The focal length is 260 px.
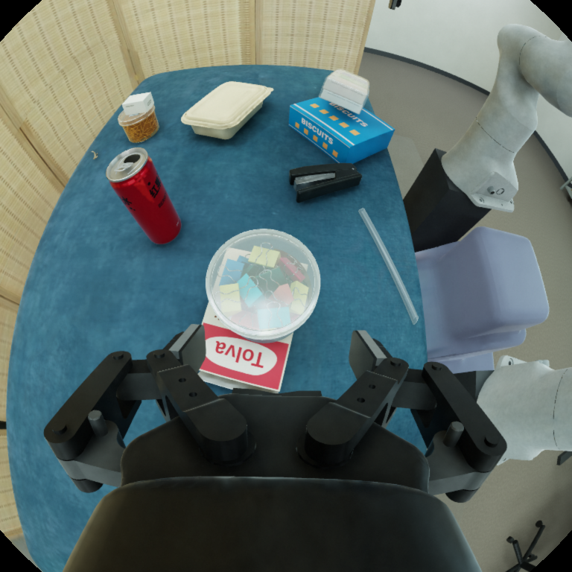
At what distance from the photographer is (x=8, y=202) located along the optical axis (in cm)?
49.8

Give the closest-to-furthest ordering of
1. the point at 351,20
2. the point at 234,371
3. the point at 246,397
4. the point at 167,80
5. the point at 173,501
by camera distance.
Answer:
the point at 173,501, the point at 246,397, the point at 234,371, the point at 167,80, the point at 351,20

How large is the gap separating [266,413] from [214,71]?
0.888 m

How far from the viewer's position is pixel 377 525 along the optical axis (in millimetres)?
18

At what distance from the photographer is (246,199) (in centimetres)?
39.3

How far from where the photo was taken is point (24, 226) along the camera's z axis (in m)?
0.610

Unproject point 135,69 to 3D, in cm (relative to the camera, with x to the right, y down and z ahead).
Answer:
(-63.0, -90.8, 68.5)

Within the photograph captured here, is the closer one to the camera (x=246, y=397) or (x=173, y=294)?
(x=246, y=397)

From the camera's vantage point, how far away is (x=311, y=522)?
0.018 m

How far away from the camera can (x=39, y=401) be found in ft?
0.831

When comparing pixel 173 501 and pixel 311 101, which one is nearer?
pixel 173 501

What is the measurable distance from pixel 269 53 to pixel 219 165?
33.54 inches

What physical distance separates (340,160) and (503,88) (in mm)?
357

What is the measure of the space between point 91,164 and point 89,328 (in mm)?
385

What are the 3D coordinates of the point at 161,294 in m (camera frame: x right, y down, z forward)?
(-0.172, 0.012, 0.331)

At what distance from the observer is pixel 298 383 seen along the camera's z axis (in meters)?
0.300

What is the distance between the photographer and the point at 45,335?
0.961ft
